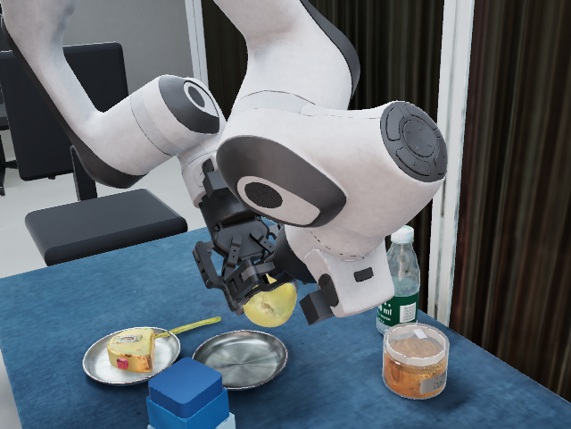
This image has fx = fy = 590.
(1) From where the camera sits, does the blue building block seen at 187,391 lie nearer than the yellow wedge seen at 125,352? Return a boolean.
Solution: True
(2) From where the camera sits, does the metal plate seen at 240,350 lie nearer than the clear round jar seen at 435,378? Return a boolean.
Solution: False
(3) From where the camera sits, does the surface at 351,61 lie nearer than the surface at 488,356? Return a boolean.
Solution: True
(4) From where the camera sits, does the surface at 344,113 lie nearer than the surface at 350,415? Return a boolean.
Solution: True
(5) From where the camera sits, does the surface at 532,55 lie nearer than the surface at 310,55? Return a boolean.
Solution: False
